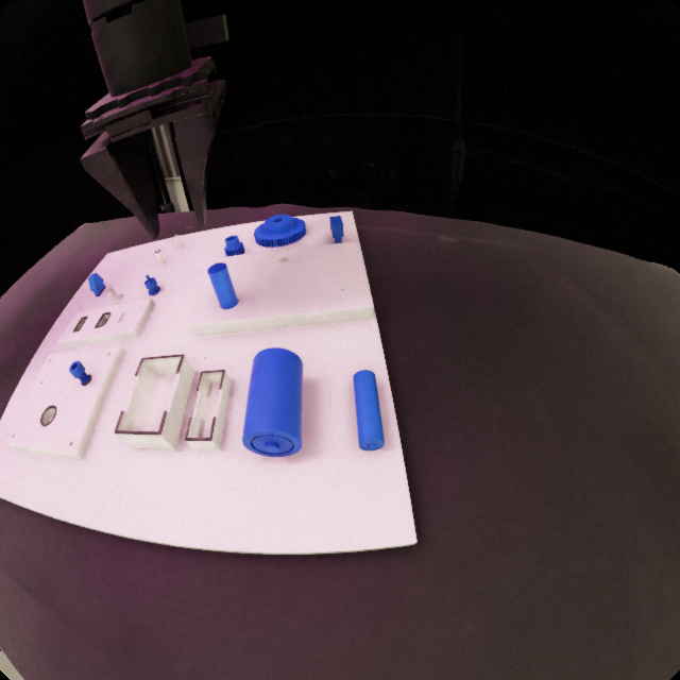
Prompt: Give me the range from the camera to the large blue cylinder @ column 282, row 427. Give it in inches. No need to be exact.
Response: approximately 6 inches

Prompt: Between the narrow blue cylinder @ column 369, row 400 and the blue cylinder peg @ column 222, row 274, which is nearer the lens?
Response: the narrow blue cylinder

Prompt: How far is the narrow blue cylinder @ column 369, row 400 away from the large blue cylinder @ column 282, row 427? Give it in inches. No need to be exact.
Response: approximately 2 inches

Prompt: How far is the large blue gear @ column 282, row 225 from me, looking through this camera? Give it in inches. No need to be exact.
Response: approximately 14 inches

Prompt: How far away does the spot at column 396, row 118 sit from the point where this was shot? Give it in inches. No need to be exact.
Response: approximately 27 inches

